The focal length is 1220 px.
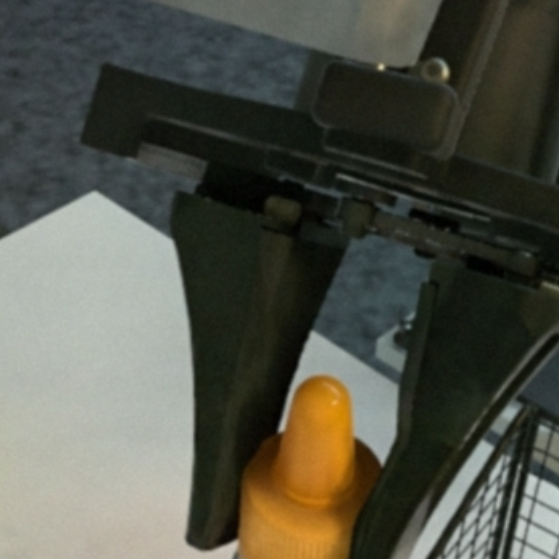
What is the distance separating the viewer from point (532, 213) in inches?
8.78

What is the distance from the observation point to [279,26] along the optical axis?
179 millimetres

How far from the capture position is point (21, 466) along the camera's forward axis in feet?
2.330

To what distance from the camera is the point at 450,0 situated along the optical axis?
0.216 meters

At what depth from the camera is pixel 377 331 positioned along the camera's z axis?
6.267 ft

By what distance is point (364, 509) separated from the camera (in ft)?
0.784

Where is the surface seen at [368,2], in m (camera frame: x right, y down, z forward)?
(0.013, -0.039, 0.172)

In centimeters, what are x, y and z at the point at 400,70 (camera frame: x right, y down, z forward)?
(2.2, -3.8, 21.8)

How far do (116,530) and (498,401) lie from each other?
45.2 cm

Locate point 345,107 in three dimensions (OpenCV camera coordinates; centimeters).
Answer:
(1.2, -3.1, 21.6)

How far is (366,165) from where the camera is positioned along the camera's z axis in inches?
8.89

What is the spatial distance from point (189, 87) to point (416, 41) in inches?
3.37

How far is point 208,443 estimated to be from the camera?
0.249 metres

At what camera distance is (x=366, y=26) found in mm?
173
